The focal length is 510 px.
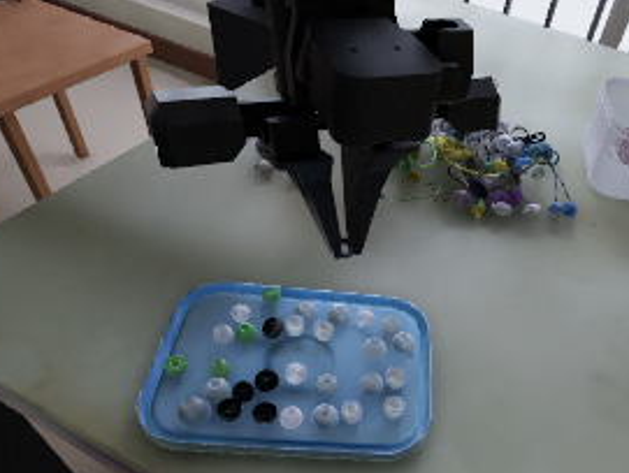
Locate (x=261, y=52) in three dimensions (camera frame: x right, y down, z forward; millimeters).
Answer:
(-57, -238, 762)

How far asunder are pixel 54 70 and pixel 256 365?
119.3cm

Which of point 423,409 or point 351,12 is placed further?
point 423,409

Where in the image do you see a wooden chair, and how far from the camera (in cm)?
[26,61], 134.4 cm

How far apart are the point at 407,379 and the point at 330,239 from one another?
98 mm

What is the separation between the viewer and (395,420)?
286 mm

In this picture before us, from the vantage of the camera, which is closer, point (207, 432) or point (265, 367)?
point (207, 432)

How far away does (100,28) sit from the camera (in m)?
1.497

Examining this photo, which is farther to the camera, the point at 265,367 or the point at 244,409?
the point at 265,367

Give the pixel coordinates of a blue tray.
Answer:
(374, 446)

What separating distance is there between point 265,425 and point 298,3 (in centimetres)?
20.9

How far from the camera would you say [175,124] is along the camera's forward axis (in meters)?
0.252

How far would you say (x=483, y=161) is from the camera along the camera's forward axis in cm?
45.7

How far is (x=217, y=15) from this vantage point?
77.5cm

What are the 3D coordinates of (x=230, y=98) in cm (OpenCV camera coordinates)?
(-3.4, -6.1, 26.2)

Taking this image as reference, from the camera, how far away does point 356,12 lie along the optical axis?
259mm

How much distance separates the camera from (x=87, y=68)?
4.405 feet

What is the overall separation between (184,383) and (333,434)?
93 millimetres

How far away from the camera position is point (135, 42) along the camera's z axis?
1445 millimetres
